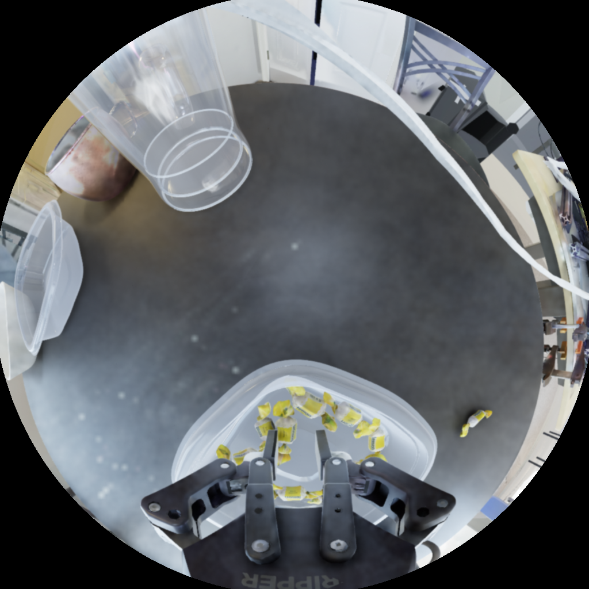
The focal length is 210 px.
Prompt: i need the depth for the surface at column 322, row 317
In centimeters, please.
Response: 15.4 cm

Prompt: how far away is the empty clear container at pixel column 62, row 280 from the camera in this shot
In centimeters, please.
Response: 11.9 cm

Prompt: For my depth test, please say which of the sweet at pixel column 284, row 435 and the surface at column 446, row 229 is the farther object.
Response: the surface at column 446, row 229

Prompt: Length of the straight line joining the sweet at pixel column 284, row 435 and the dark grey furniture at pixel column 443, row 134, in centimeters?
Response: 104.0 cm

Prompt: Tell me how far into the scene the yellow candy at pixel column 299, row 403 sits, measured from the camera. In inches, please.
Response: 5.1 in

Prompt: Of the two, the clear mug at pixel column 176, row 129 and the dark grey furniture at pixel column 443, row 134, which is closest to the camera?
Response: the clear mug

